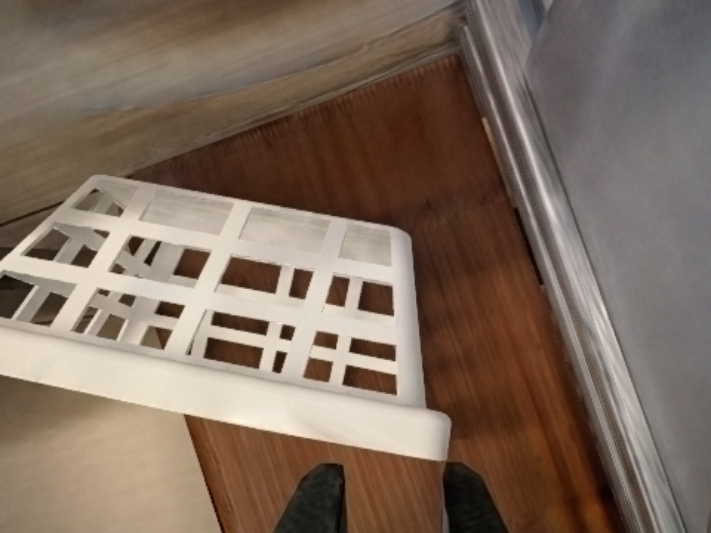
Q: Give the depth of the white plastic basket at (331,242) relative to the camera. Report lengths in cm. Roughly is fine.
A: 14 centimeters
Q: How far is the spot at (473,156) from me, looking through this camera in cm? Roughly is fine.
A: 20 centimeters
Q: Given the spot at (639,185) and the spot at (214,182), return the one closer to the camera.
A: The spot at (639,185)
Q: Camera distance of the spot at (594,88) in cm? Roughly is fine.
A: 11 centimeters
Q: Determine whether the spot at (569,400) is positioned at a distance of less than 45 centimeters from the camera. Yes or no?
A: Yes
